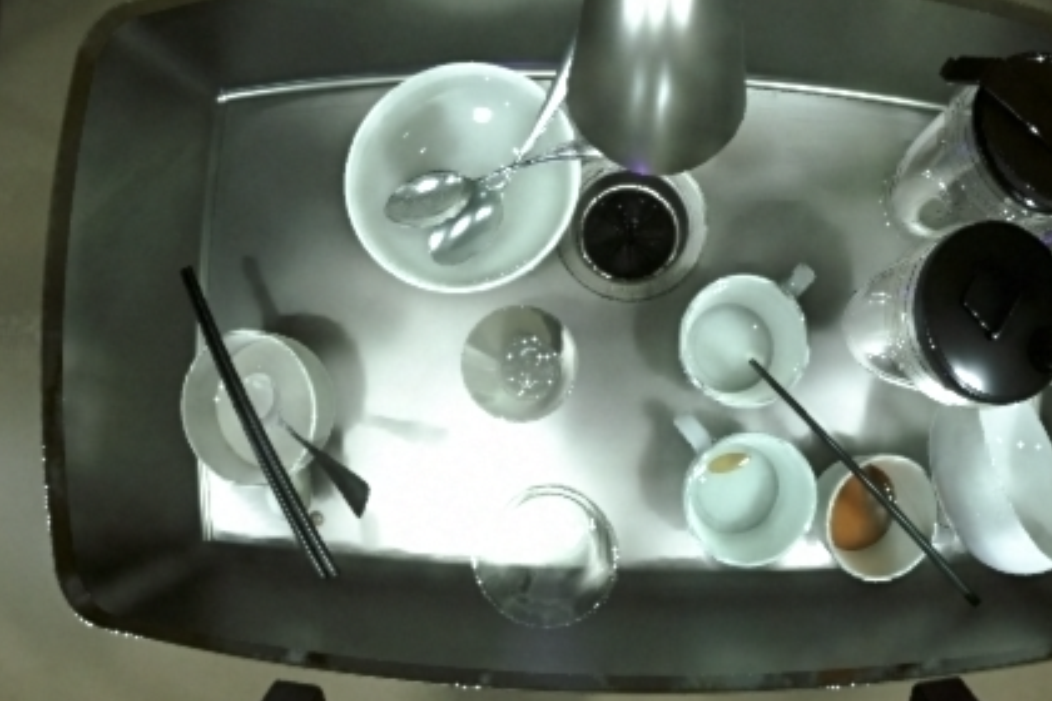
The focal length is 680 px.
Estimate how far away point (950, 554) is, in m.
0.510
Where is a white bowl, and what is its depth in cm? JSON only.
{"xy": [1003, 471], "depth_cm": 49.9}
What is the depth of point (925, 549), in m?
0.433
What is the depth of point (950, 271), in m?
0.305
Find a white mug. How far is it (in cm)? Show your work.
Position in the image: (737, 516)
Edge pixels: (743, 433), (756, 565)
Apparent size = √((756 - 743)² + (565 - 433)²) = 133 px
Real size ≈ 9.2 cm
Distance = focal length × real size / apparent size = 680 × 9.2 / 133 = 47.0 cm
